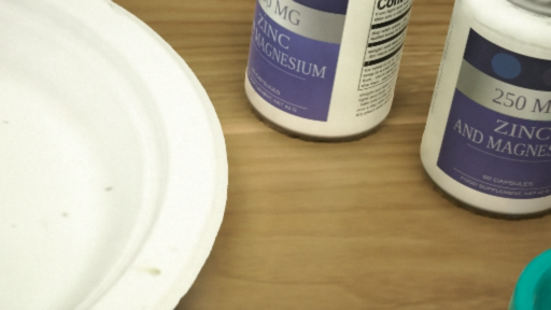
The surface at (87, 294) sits 34.7 cm from the camera.
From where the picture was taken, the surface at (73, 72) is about 41.2 cm away.
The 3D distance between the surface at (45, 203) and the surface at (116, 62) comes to 5.2 cm.
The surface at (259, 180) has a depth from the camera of 40.0 cm.
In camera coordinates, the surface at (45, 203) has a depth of 37.7 cm.
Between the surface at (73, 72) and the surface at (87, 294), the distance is 8.9 cm.
